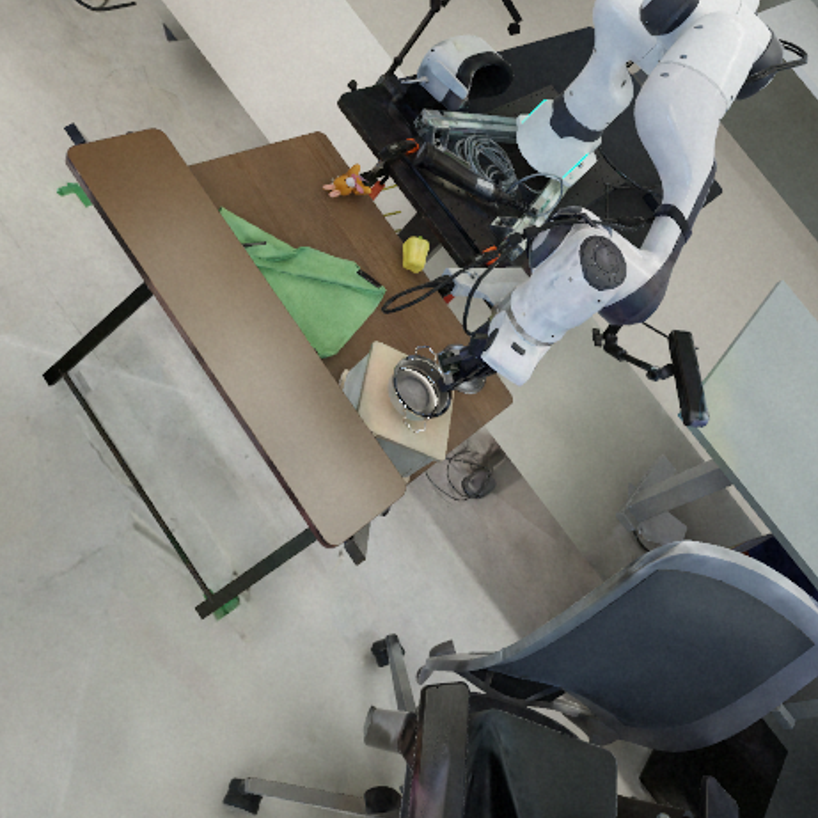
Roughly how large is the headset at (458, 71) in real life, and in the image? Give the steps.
True size ≈ 20.5 cm
Opposite edges: (406, 91), (500, 56)
Apparent size = √((500 - 406)² + (91 - 56)²) = 100 px
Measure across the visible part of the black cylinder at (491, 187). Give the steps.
True size ≈ 26.7 cm
Opposite edges: (418, 151), (539, 211)
Apparent size = √((539 - 418)² + (211 - 151)²) = 135 px
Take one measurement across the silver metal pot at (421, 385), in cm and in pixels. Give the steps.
True size ≈ 10.0 cm
Opposite edges: (399, 361), (439, 415)
Apparent size = √((439 - 399)² + (415 - 361)²) = 67 px
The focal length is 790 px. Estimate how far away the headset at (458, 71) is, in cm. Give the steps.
Depth = focal length × true size / apparent size = 790 × 20.5 / 100 = 161.9 cm
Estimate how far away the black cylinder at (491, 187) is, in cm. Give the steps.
Depth = focal length × true size / apparent size = 790 × 26.7 / 135 = 156.2 cm
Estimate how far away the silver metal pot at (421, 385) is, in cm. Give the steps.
Depth = focal length × true size / apparent size = 790 × 10.0 / 67 = 117.9 cm
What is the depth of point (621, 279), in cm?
92.5
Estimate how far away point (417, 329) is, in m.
1.398
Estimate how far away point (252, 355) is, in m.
1.045
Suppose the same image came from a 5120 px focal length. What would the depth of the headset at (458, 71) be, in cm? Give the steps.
Depth = focal length × true size / apparent size = 5120 × 20.5 / 100 = 1049.6 cm
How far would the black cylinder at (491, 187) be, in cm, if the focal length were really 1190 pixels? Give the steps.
Depth = focal length × true size / apparent size = 1190 × 26.7 / 135 = 235.4 cm
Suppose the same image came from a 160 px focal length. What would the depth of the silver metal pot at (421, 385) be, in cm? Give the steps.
Depth = focal length × true size / apparent size = 160 × 10.0 / 67 = 23.9 cm
